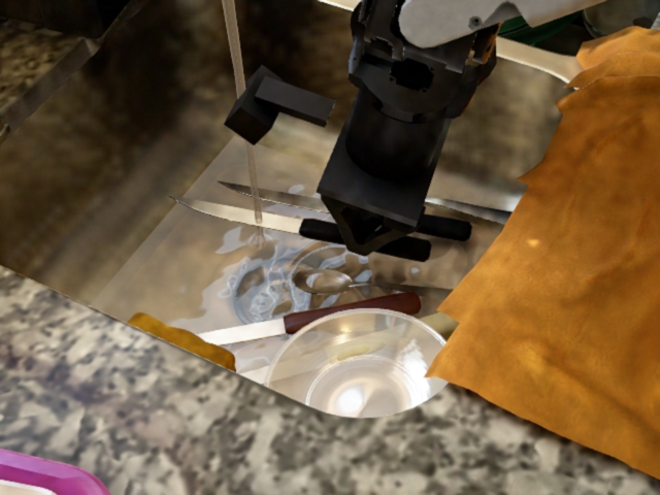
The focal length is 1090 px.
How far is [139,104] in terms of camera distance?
0.83 meters

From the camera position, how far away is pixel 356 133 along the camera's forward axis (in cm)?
66.9

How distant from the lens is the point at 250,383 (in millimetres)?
545

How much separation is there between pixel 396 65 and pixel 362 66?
2.4 cm

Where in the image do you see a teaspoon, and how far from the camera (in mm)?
(439,294), 762 mm

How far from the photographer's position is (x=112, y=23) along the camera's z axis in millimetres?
753

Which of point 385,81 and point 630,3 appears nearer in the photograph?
point 385,81

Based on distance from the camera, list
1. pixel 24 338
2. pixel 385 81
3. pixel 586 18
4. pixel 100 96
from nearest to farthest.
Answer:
pixel 24 338 < pixel 385 81 < pixel 100 96 < pixel 586 18

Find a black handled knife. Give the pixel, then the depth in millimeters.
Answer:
(312,232), 774 millimeters

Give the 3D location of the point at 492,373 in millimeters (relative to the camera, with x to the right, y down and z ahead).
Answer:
(80, 62, 535)

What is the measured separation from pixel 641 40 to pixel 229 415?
1.208 ft

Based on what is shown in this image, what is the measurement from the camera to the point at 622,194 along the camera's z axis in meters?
0.61

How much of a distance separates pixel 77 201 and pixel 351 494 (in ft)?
1.25

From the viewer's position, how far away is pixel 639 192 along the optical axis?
0.61 metres

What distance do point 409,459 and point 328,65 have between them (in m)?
0.40

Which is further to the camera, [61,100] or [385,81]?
[61,100]

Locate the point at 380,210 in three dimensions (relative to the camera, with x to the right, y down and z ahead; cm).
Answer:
(3.1, -2.2, 66.7)

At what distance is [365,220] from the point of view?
0.77m

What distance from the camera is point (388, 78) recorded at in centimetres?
63.9
